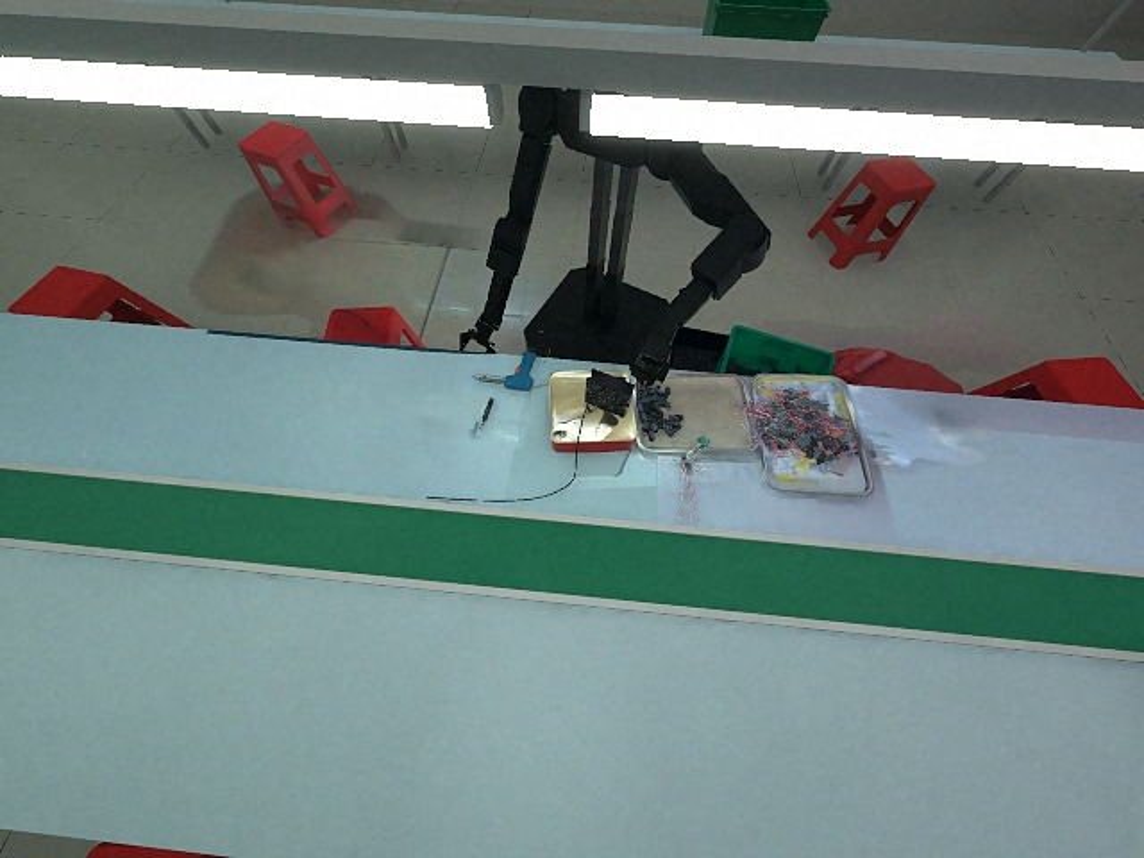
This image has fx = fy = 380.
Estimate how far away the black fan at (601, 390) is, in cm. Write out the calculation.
True span ≈ 12.4 cm
Opposite edges: (586, 384), (630, 402)
Apparent span = √((630 - 586)² + (402 - 384)²) = 48 px
Distance = focal length × true span / apparent span = 380 × 12.4 / 48 = 98.2 cm
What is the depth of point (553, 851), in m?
0.73
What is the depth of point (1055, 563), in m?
0.95
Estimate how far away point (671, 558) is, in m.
0.96
